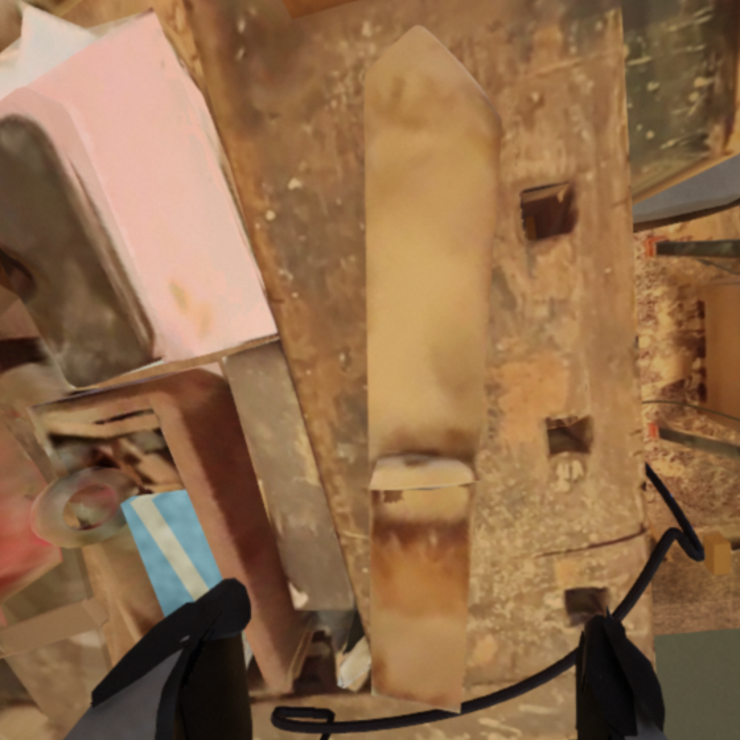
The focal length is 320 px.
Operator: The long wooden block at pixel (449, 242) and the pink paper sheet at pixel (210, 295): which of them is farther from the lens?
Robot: Of the long wooden block at pixel (449, 242) and the pink paper sheet at pixel (210, 295), the one farther from the camera is the pink paper sheet.
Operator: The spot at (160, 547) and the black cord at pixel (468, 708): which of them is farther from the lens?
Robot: Of the spot at (160, 547) and the black cord at pixel (468, 708), the one farther from the camera is the spot at (160, 547).
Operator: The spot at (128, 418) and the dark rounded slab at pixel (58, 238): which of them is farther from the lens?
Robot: Of the spot at (128, 418) and the dark rounded slab at pixel (58, 238), the one farther from the camera is the spot at (128, 418).
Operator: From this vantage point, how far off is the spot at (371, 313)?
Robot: From the viewpoint of this photo, the spot at (371, 313) is 157 millimeters away.
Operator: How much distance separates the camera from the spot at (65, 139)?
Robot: The estimated depth of the spot at (65, 139) from the camera is 243 millimeters.
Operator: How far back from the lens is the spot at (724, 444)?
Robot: Relative to the camera, the spot at (724, 444) sits at a depth of 677 millimeters.
